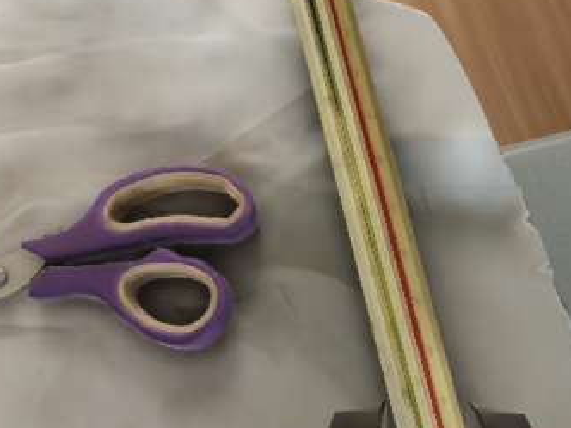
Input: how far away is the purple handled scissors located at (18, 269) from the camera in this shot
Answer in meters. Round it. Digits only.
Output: 0.34
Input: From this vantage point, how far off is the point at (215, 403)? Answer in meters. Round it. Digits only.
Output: 0.32
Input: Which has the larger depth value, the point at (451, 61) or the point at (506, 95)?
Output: point at (506, 95)
